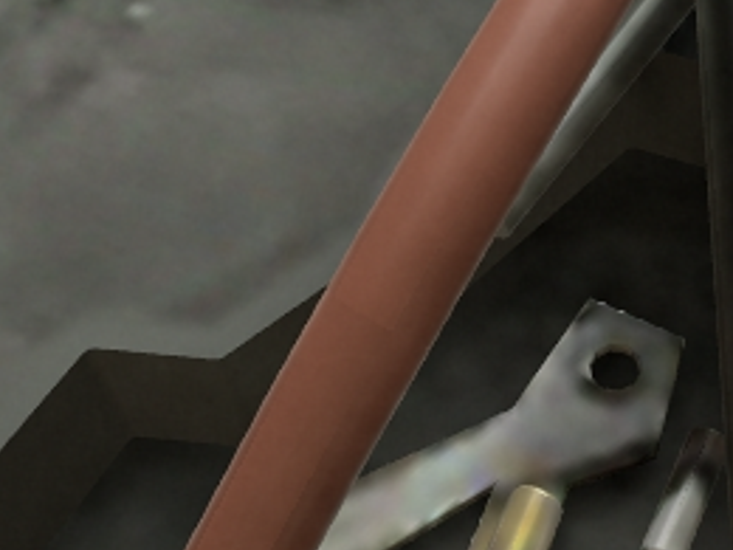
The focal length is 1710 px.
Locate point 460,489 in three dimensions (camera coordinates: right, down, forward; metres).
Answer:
(0.009, 0.020, 0.162)

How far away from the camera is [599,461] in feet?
0.531

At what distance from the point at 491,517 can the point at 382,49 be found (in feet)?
0.156

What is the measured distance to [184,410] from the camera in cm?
16.4

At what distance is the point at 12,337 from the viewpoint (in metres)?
0.157

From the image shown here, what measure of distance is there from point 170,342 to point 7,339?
15mm

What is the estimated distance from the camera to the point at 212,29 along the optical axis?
0.573 ft

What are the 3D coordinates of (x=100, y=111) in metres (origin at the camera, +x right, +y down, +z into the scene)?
(-0.027, -0.016, 0.170)

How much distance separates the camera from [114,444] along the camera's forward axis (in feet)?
0.553

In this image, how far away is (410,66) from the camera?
0.558 ft

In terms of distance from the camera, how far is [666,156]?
18.2 centimetres

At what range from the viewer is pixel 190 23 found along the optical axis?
175mm

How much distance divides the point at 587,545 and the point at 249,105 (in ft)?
0.176

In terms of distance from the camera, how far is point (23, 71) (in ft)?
0.571

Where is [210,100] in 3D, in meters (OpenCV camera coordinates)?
(-0.016, -0.017, 0.170)
